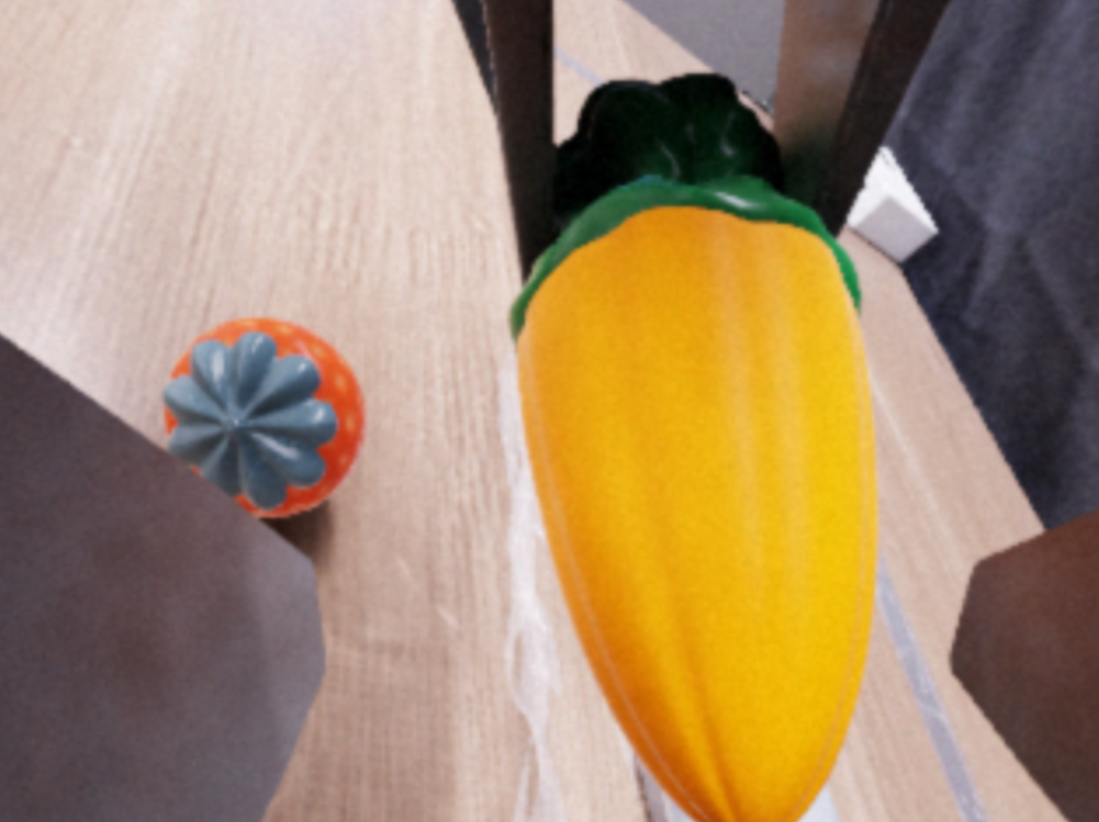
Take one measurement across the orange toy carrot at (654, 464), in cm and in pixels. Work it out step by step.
Physical size ≈ 3.2 cm
Endpoints: (532, 477), (874, 441)
Size in pixels = √((874 − 532)² + (477 − 441)²) = 344 px
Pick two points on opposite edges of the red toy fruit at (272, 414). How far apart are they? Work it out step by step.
Physical size ≈ 4.4 cm
Endpoints: (186, 351), (350, 471)
Size in pixels = √((350 − 186)² + (471 − 351)²) = 203 px
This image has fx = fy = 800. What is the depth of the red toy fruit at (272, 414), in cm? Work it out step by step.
Depth = focal length × physical size / size in pixels = 800 × 4.4 / 203 = 17.3 cm
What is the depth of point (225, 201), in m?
0.259
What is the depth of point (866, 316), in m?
0.615
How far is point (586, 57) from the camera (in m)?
0.554
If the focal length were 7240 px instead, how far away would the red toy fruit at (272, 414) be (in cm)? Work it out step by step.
Depth = focal length × physical size / size in pixels = 7240 × 4.4 / 203 = 156.9 cm
